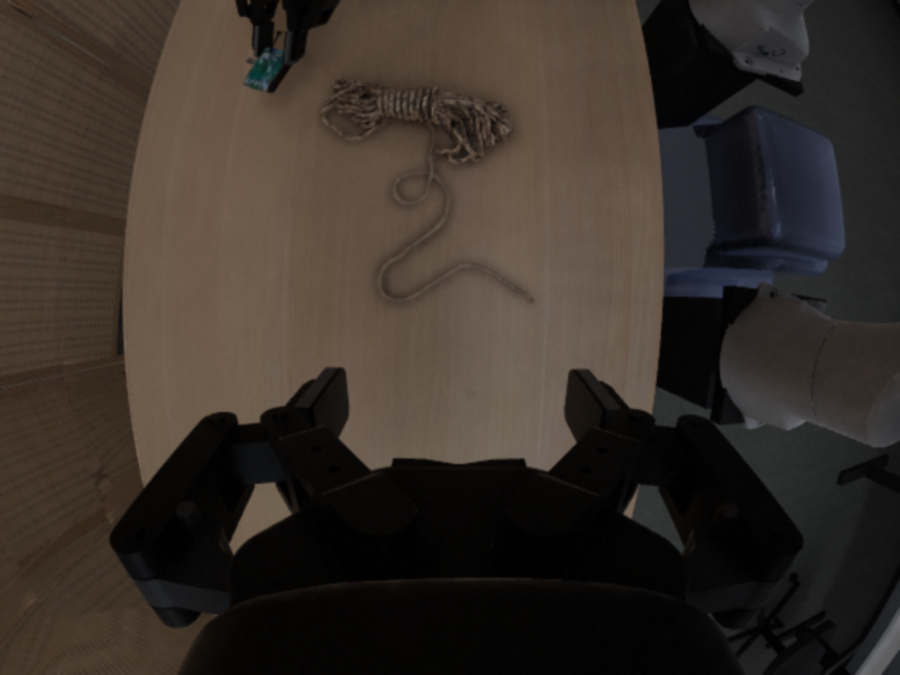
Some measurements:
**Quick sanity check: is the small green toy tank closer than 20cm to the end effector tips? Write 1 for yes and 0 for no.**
0

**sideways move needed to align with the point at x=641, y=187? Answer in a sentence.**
Compared with the fingertips, the point at x=641, y=187 sits off to the side by 21.3cm to the right.

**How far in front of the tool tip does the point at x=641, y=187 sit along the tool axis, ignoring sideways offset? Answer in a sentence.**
In the gripper's forward direction, the gap from the tips to the point at x=641, y=187 measures 28.4cm.

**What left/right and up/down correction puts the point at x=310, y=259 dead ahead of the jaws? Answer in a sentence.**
You point straight at the point at x=310, y=259 after moving 15.7cm to the left and 2.7cm up.

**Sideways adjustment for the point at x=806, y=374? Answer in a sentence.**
To be in line with the point at x=806, y=374, the fingertips should slide 33.4cm to the right.

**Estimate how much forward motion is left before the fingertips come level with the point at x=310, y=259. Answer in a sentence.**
Measured along the approach axis, the fingertips are short of the point at x=310, y=259 by 26.5cm.

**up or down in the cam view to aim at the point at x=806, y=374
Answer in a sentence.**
In the gripper's camera frame, the direction toward the point at x=806, y=374 is down.

